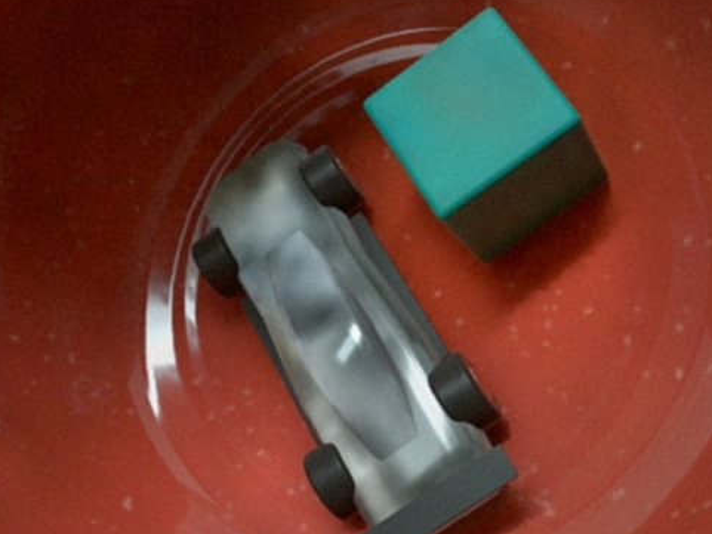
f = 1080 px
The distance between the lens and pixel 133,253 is 20.5 cm.
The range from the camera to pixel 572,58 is 18.5 cm.
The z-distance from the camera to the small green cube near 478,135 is 16.2 cm.
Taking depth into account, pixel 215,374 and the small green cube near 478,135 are 6.8 cm apart.
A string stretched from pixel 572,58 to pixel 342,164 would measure 4.3 cm.
